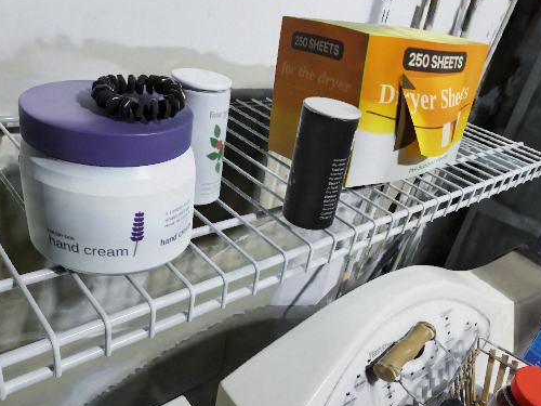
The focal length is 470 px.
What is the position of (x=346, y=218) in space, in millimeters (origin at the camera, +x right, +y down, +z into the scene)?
(166, 34, 1001)

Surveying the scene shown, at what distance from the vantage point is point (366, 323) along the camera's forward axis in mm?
521

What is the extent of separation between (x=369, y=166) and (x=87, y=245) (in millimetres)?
237

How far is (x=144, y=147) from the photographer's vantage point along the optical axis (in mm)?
246

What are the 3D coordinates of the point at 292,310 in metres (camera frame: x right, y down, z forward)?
(0.051, 0.242, 1.042)

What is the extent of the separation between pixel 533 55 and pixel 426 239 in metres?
0.571

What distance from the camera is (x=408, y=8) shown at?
31.45 inches

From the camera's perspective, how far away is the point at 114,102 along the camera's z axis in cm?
24.7

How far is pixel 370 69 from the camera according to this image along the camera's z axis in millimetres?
361

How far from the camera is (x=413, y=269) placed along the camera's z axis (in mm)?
631

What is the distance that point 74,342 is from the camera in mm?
670

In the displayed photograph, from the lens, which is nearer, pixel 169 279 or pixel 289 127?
pixel 289 127

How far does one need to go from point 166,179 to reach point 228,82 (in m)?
0.103

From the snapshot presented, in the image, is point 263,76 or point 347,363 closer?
point 347,363

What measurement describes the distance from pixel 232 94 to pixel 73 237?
427mm

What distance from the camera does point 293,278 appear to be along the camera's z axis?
0.980 metres

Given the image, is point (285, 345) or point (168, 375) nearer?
point (285, 345)
